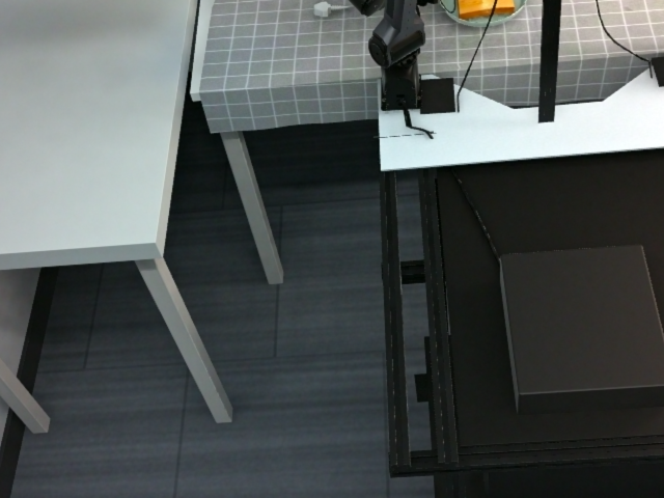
Which of the surface at (483, 210) and the surface at (410, 291) is at the front, depth-wise?
Answer: The surface at (483, 210).
Is the surface at (524, 258) farther from the camera than the surface at (340, 412)?
Answer: No.
Calculate the distance from the surface at (136, 421) to the surface at (483, 210). Answer in cm.
Answer: 111cm.
What's the depth to the surface at (208, 378) (cm)?
Answer: 215cm.
